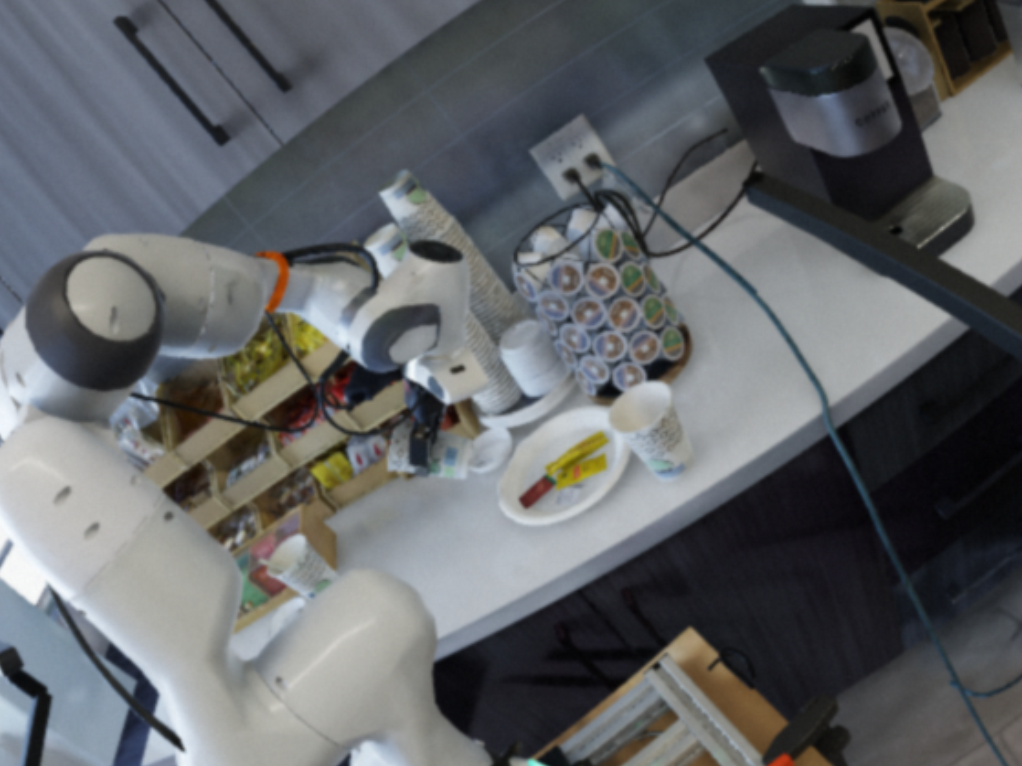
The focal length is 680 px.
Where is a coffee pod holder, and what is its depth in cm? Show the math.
Pixel: (624, 339)
Endpoints: (550, 337), (654, 272)
Apparent span = sqrt((654 - 550)^2 + (337 - 272)^2) = 123 px
True span ≈ 18.4 cm
Distance from the camera = focal length * true span / apparent span = 680 * 18.4 / 123 = 101.7 cm
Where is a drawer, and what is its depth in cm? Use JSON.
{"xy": [887, 423], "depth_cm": 77.0}
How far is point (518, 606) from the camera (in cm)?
86.7
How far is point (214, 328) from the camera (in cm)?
58.7
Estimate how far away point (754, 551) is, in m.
0.86
